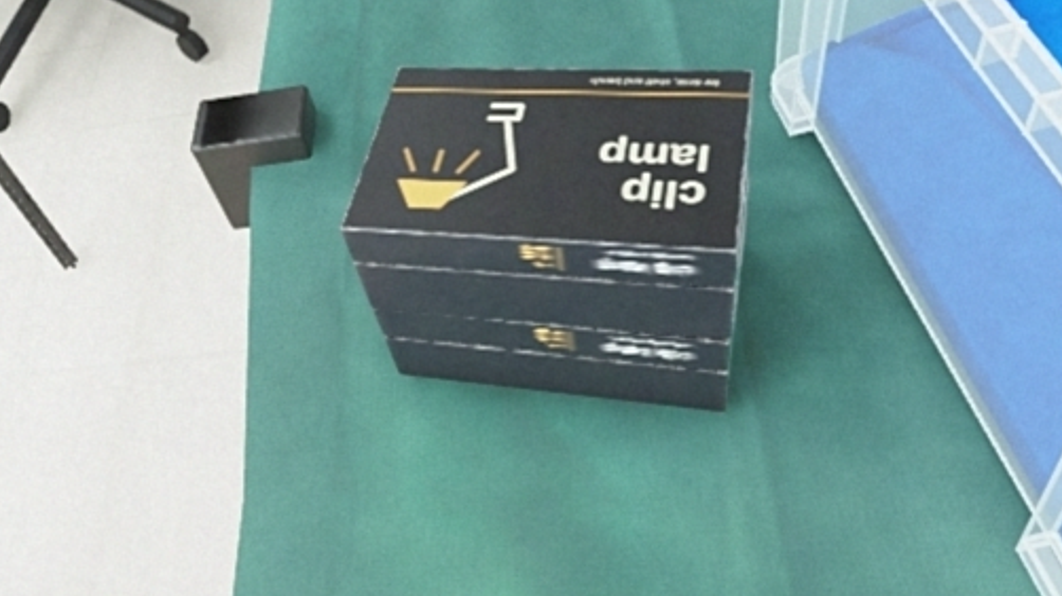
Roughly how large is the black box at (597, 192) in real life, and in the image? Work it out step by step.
Physical size: about 14.1 cm
Opposite edges: (361, 173), (742, 205)
Size in the image = sqrt((742 - 361)^2 + (205 - 173)^2) = 382 px
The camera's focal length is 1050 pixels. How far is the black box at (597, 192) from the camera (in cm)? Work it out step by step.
Distance from the camera = focal length * physical size / size in the image = 1050 * 14.1 / 382 = 38.8 cm
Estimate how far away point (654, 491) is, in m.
0.414
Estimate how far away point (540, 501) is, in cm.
42.1
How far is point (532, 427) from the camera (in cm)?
44.2
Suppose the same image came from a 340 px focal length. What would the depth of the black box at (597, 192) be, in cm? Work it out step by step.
Distance from the camera = focal length * physical size / size in the image = 340 * 14.1 / 382 = 12.5 cm
